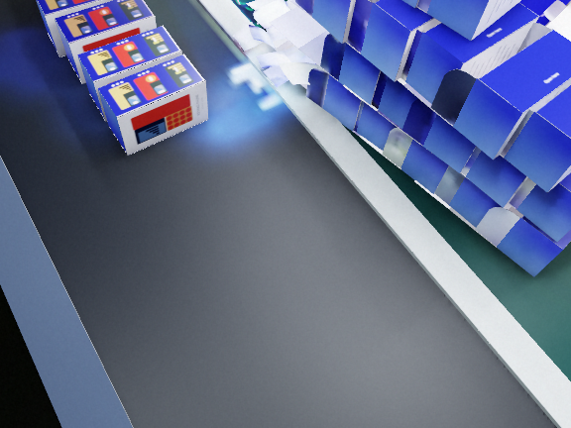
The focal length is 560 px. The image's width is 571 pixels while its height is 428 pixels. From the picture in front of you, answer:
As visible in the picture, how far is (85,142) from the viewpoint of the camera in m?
0.752

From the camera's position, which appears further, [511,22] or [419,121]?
[419,121]

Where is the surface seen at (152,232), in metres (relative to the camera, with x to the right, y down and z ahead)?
(-0.164, 0.023, 0.687)

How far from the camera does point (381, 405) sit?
59.8 cm

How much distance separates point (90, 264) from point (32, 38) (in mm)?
409

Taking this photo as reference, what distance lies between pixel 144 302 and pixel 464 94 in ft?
1.362

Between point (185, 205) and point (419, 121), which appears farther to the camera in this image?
point (185, 205)

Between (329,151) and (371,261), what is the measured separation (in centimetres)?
16.9

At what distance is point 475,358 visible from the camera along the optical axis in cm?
63.3

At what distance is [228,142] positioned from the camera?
30.28 inches

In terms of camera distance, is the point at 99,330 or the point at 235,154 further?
the point at 235,154

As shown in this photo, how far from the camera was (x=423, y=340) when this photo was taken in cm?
63.9

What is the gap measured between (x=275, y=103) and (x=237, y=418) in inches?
17.36

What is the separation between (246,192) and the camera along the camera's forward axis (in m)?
0.728

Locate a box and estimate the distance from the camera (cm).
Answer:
(470,55), 56.4 cm

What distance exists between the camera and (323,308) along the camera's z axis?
65.1 cm

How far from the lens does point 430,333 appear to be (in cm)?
64.4

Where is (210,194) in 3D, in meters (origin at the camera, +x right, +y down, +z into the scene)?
(-0.097, -0.025, 0.722)
